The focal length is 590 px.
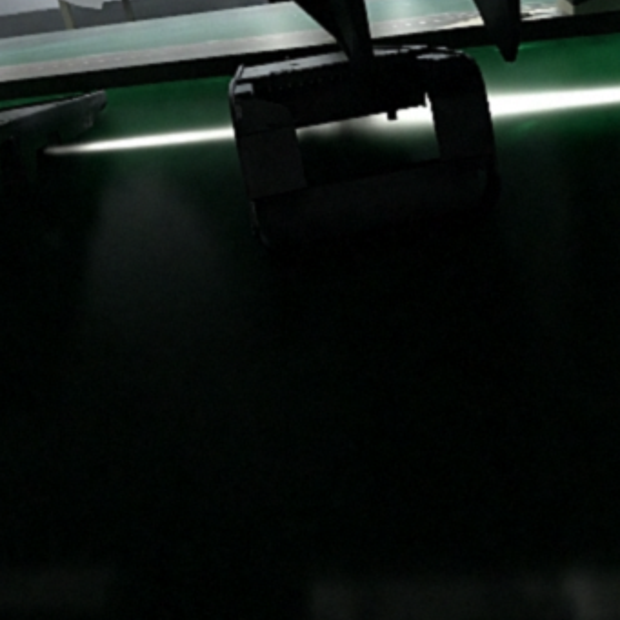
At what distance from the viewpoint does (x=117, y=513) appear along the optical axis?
0.122 metres

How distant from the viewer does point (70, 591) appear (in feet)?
0.366

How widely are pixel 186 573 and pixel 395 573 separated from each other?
0.111 ft

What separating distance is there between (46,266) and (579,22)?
33.1cm

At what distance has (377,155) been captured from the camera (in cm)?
23.5

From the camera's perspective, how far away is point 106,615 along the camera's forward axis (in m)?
0.107

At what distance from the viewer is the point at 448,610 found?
0.322 ft

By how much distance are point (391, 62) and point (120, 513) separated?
0.574 ft

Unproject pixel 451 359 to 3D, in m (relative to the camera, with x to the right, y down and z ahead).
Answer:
(0.032, 0.009, 0.137)

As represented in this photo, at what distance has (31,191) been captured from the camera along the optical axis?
0.853 ft

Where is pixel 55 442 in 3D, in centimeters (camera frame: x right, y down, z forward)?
(-5.3, 2.5, 13.8)

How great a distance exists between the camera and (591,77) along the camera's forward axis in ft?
0.897

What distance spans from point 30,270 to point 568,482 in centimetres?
17.0

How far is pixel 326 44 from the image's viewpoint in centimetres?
36.2
